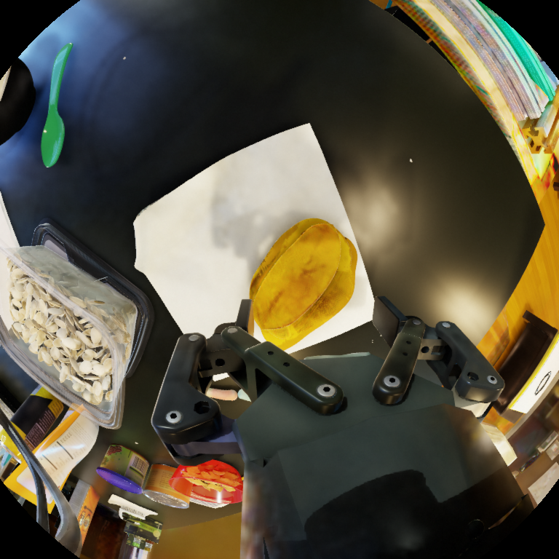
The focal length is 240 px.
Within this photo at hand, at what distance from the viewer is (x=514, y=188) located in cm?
15.7

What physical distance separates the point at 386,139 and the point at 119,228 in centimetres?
22.6

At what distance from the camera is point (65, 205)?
0.487 ft

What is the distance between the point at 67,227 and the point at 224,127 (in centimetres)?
17.2

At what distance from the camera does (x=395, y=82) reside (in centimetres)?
12.9

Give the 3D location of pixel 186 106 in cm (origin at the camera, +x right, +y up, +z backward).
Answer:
(-6.9, 12.8, -13.3)

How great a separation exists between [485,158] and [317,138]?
0.178 m

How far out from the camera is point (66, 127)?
4.82 inches

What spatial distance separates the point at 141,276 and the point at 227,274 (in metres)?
0.076

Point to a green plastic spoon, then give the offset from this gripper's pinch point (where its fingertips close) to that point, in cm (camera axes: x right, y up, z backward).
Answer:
[53, 153], offset (-23.7, 13.5, 4.6)

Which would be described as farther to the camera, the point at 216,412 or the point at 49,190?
the point at 49,190

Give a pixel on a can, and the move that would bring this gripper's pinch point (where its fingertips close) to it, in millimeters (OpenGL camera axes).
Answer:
[127,461], offset (-275, -282, -77)

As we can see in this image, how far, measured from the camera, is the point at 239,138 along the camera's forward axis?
14.5 centimetres

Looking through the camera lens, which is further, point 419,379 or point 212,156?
point 212,156

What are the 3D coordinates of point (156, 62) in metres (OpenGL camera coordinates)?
(-0.100, 0.176, -0.115)

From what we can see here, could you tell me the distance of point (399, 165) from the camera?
154mm

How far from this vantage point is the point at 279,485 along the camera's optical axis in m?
0.035

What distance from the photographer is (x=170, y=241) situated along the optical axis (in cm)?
16.3
